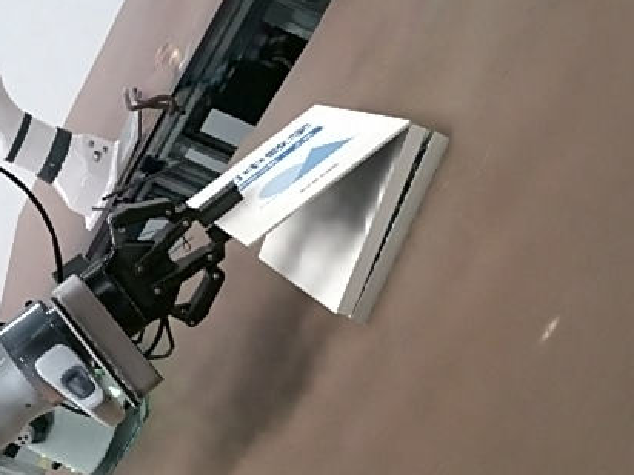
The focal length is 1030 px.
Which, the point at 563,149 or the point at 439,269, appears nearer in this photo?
the point at 563,149

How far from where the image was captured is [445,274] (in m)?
0.804

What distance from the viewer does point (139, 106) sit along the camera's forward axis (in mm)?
1899

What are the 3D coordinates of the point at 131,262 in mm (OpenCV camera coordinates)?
(-167, 22, 916)

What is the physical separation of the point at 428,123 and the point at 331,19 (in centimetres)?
39.8

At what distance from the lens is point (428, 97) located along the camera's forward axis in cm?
95.0

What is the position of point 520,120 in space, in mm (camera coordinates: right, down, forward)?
(153, -88, 793)

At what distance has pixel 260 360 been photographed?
1.061 meters

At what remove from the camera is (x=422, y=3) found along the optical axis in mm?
1045

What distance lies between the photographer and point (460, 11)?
3.147 ft

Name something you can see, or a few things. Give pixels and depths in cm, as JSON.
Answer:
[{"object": "white book", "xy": [297, 203], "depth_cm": 85.1}]

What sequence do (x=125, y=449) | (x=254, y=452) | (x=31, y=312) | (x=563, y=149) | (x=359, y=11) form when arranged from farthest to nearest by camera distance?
(x=125, y=449) > (x=359, y=11) > (x=254, y=452) > (x=31, y=312) > (x=563, y=149)

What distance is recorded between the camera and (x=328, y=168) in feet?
2.894

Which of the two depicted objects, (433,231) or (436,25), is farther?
(436,25)

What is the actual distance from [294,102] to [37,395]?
552mm

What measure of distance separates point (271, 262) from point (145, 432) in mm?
382

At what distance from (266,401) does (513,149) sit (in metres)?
0.372

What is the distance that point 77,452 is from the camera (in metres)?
1.353
